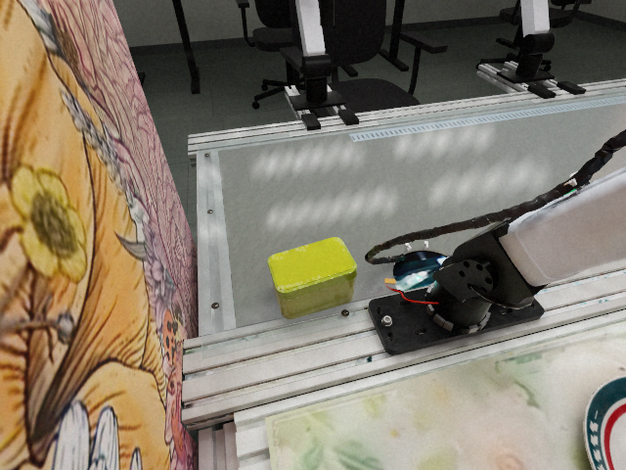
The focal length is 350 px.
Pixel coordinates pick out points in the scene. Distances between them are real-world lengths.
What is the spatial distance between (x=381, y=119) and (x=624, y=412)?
2.164 feet

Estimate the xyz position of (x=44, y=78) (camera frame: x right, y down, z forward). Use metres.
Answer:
(-0.151, -0.088, 0.195)

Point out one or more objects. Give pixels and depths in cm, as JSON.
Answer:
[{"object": "yellow-green box", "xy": [330, 293], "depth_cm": 40.2}]

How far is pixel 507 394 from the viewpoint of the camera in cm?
34.7

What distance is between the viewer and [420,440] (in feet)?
1.04

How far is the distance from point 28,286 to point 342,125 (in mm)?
717

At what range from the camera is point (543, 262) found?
0.27m

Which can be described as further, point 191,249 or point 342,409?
point 191,249

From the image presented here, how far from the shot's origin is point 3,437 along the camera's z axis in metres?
0.12

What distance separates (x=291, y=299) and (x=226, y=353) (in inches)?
3.76

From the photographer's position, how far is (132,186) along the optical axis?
1.034 feet

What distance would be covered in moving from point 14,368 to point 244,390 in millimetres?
257

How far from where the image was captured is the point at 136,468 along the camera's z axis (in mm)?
224

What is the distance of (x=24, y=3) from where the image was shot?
188 mm

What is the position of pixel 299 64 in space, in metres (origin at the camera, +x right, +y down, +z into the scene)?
(-0.050, -0.640, 1.300)

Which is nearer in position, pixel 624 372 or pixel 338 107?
pixel 624 372

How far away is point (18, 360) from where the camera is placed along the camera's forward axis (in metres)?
0.14

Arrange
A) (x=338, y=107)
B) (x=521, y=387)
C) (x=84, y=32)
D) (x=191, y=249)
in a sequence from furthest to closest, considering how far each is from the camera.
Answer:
1. (x=338, y=107)
2. (x=191, y=249)
3. (x=521, y=387)
4. (x=84, y=32)
